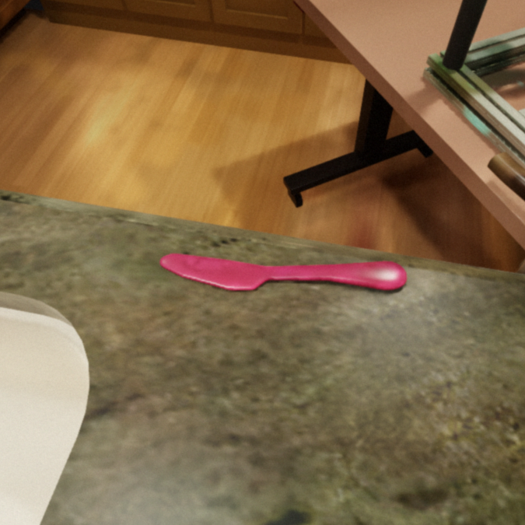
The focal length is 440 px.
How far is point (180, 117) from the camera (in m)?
1.727
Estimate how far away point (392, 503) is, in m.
0.233
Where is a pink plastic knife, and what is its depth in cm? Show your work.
Location: (194, 267)
Endpoints: (168, 270), (406, 279)
Size in the image = sqrt((406 - 168)^2 + (279 - 270)^2) = 238 px
True size ≈ 16.3 cm
Distance = focal length * true size / size in the image = 440 * 16.3 / 238 = 30.1 cm
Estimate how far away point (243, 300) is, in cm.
29.6
